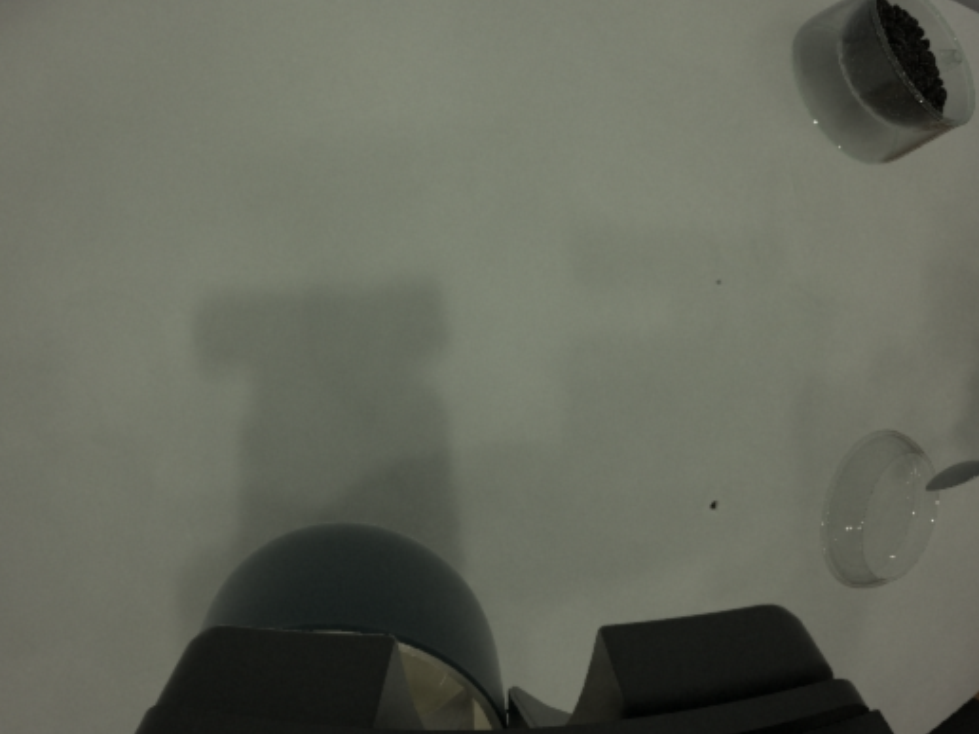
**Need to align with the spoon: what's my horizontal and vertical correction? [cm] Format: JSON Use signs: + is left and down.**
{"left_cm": -25.7, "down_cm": 0.0}

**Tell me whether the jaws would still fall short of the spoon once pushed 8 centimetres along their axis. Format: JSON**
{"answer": true}

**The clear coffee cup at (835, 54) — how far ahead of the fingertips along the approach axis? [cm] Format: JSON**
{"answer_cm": 16.3}

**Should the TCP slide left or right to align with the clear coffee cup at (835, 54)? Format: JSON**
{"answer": "right"}

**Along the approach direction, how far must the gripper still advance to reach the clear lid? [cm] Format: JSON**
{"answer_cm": 12.5}

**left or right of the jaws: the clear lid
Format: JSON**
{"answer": "right"}

